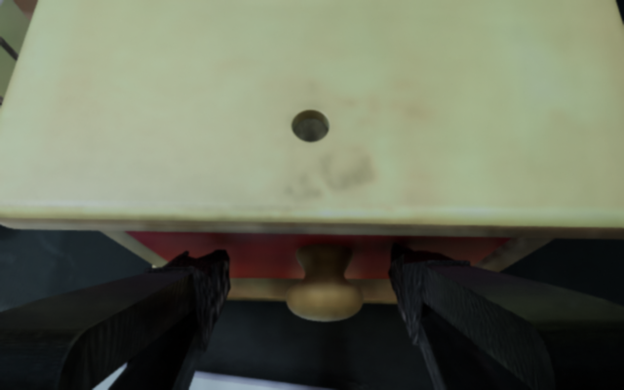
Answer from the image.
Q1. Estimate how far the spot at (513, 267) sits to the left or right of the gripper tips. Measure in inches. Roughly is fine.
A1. 4 in right.

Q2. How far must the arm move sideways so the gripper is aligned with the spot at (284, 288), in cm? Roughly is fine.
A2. 1 cm left.

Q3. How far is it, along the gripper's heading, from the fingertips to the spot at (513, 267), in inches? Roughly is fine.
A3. 2 in.

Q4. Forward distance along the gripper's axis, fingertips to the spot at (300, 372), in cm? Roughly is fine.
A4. 2 cm.

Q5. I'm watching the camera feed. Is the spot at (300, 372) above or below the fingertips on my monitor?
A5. Below.

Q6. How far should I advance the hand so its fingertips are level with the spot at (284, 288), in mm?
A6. 35 mm.

